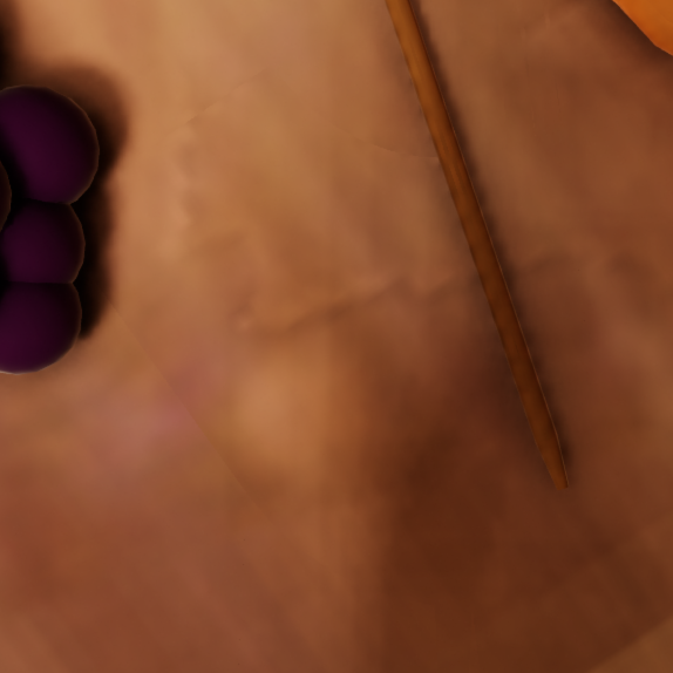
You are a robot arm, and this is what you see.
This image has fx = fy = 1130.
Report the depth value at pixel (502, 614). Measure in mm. 108
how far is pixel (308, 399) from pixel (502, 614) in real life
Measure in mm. 28
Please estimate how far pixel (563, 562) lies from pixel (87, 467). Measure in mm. 46
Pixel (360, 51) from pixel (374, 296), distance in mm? 22
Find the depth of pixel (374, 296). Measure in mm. 106
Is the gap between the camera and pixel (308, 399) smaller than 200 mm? yep
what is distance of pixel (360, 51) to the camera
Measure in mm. 105
